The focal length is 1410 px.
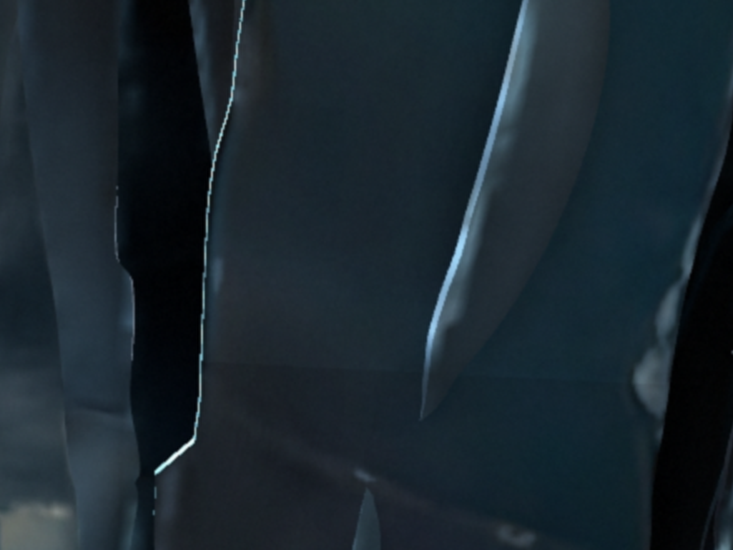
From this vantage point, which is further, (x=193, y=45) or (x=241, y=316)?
(x=193, y=45)

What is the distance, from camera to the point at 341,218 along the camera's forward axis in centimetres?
15.4

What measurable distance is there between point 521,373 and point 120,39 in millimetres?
65

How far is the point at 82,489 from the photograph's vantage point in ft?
0.63

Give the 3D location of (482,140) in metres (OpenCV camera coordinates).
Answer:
(0.013, -0.015, 0.155)

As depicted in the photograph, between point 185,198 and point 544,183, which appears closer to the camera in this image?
point 544,183

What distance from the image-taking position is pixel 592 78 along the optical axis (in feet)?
0.51

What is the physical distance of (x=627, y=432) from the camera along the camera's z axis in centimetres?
16.5

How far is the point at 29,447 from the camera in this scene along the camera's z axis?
193 mm

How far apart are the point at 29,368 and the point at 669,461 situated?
86 millimetres

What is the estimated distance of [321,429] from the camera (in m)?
0.16

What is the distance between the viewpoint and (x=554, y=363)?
161mm

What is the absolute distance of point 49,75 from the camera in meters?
0.18

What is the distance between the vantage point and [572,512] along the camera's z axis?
16.7cm

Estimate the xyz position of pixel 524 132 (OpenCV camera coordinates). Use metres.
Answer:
(0.017, -0.015, 0.151)

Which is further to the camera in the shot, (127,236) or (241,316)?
(127,236)

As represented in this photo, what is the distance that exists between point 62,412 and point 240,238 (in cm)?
5.4

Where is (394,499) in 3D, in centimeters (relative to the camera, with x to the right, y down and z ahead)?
(0.3, 2.6, 16.3)

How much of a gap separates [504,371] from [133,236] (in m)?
0.05

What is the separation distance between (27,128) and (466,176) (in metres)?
0.06

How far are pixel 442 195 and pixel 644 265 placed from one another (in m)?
0.03
